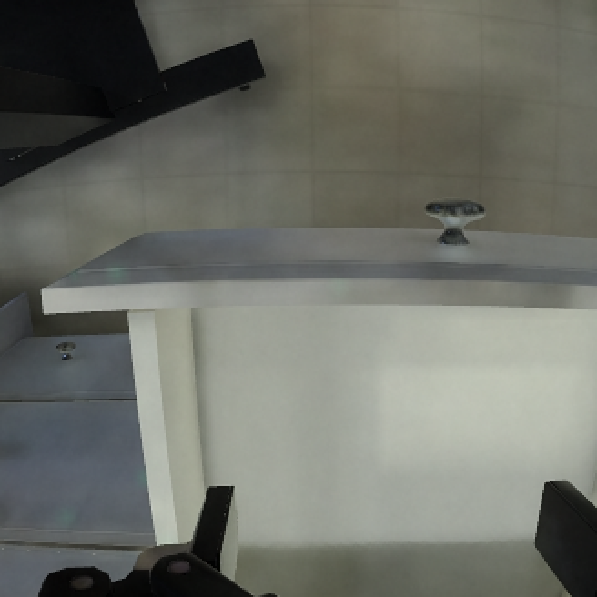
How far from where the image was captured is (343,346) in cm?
36.7

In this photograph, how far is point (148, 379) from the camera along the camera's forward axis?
26.7 cm

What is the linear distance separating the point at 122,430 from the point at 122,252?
405 millimetres

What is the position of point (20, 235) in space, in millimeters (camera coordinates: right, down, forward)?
(-527, -135, 1075)

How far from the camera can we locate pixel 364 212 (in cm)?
108.2

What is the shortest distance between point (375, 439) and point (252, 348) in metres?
0.101

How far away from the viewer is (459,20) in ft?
3.284

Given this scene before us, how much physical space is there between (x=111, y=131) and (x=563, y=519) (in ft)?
3.124

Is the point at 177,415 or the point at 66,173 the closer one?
the point at 177,415

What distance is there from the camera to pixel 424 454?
38.5 centimetres

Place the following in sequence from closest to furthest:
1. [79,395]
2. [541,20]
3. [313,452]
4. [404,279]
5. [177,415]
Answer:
[404,279] < [177,415] < [313,452] < [79,395] < [541,20]

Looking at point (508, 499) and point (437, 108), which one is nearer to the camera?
point (508, 499)

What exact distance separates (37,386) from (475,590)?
622 mm

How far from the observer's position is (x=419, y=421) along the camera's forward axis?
0.380m

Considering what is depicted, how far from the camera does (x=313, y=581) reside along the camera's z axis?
0.409 m

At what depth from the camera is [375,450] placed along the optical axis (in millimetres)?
384

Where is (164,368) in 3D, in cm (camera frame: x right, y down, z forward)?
(-6.3, 3.2, 27.9)
